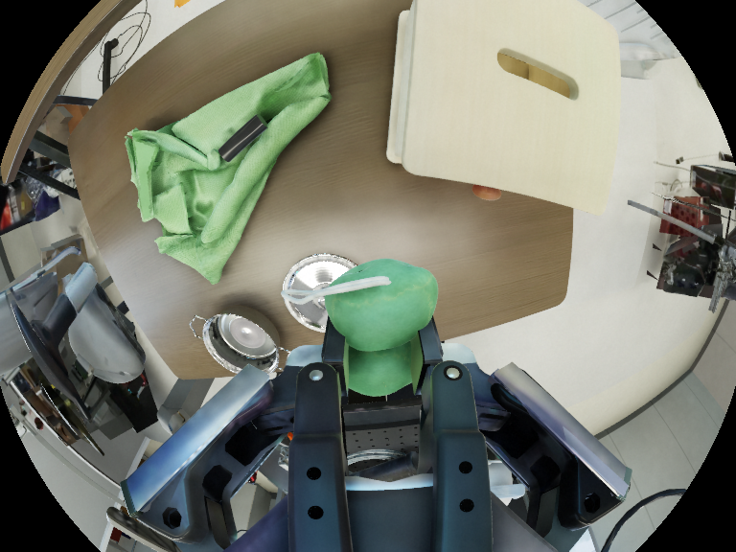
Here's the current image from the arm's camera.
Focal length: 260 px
Along the camera's viewing axis, the green cloth at x=225, y=157 is 18 centimeters out.
The depth of the grey office chair at x=106, y=357 is 61 centimeters.
Of the spot at pixel x=402, y=418 and the spot at pixel x=427, y=49, the camera is farther from the spot at pixel x=402, y=418.
The wooden box at x=456, y=58 appears at a camera distance of 9 centimeters.
The vector from the green cloth at x=225, y=157 to the grey office chair at x=106, y=357 has a length of 105 centimeters.
Between the spot at pixel x=489, y=35 and the spot at pixel x=181, y=346, the one that comes first in depth is the spot at pixel x=489, y=35.
